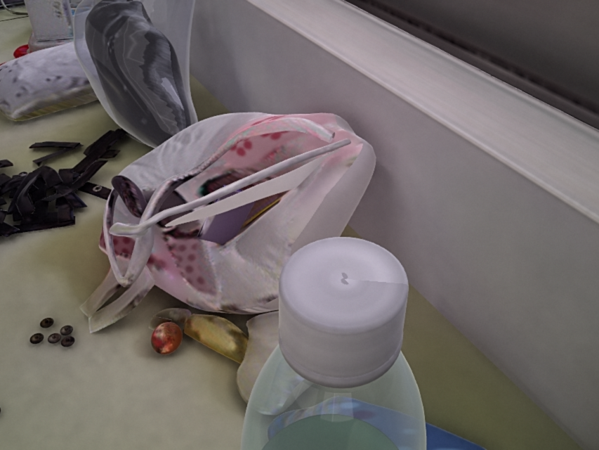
Report the depth value at the point at (x=369, y=380).
Options: 0.134 m | 0.200 m
=> 0.134 m
the depth at the point at (x=276, y=174)?
Options: 0.204 m | 0.292 m | 0.418 m | 0.143 m
=> 0.418 m
what depth is the point at (x=295, y=222) at
Options: 3.556 m | 1.656 m | 0.359 m | 0.771 m
=> 0.359 m
Which is closest to the camera between the white packet at (x=39, y=77) and the white plastic bag at (x=218, y=252)?
Options: the white plastic bag | the white packet
=> the white plastic bag
Checking: how far is the point at (x=358, y=195) from my camera right now?
Options: 0.183 m | 0.774 m | 0.377 m | 1.590 m
=> 0.377 m
Estimate the camera's range to the point at (x=234, y=26).
Options: 0.560 m | 0.288 m
=> 0.560 m
Compute the depth of the point at (x=206, y=355) in camera coordinates.
Options: 0.141 m | 0.234 m | 0.388 m
=> 0.388 m
Report the depth value at the point at (x=491, y=446).
Options: 0.958 m | 0.335 m | 0.566 m
=> 0.335 m
